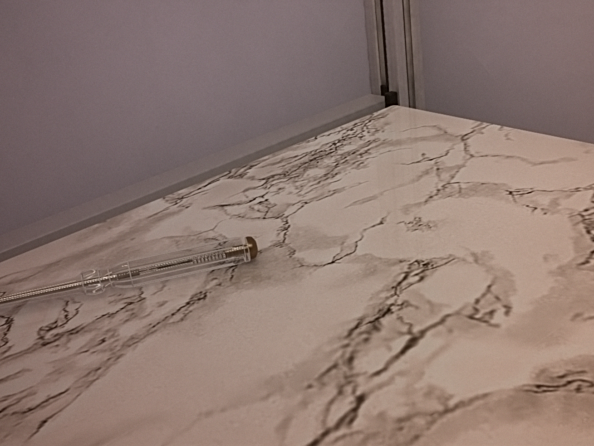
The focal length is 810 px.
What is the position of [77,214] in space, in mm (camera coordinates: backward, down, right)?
(-468, -5, -126)

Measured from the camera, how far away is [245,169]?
1.617ft

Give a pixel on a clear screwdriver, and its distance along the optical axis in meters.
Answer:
(170,264), 0.360 meters

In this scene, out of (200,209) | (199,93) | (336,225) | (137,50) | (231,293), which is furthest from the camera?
(199,93)

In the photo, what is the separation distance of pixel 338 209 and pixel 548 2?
8.69 inches

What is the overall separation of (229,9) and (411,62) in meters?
0.161

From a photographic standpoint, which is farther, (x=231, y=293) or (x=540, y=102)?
(x=540, y=102)

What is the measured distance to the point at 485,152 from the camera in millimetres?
473

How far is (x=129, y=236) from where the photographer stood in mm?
420

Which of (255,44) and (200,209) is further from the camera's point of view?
(255,44)

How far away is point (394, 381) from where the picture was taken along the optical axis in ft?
0.915

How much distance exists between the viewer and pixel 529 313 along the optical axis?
30.8cm

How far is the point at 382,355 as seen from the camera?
29.4cm

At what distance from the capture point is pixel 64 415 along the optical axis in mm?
283

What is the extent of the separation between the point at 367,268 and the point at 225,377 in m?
0.093

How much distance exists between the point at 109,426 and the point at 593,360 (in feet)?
0.545

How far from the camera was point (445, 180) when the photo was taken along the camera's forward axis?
1.443ft

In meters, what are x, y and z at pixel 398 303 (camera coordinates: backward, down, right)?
(-0.326, 0.032, 0.041)
